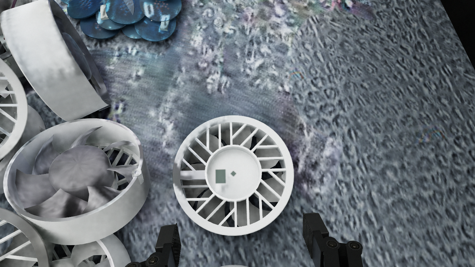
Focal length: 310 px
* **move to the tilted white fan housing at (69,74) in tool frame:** Left: 9.5 centimeters, up: 8.1 centimeters, forward: 3.7 centimeters
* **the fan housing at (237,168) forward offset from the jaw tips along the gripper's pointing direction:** 3.0 centimeters
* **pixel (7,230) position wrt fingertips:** Left: 15.4 centimeters, down: 2.1 centimeters, forward: 3.0 centimeters
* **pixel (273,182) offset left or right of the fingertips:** Right: 2.5 centimeters
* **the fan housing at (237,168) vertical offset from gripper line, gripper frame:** Up: 2.0 centimeters
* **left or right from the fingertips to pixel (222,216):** Left
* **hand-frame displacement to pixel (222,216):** Left: 1.1 centimeters, down: 1.1 centimeters, forward: 2.3 centimeters
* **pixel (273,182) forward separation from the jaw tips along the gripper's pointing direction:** 3.5 centimeters
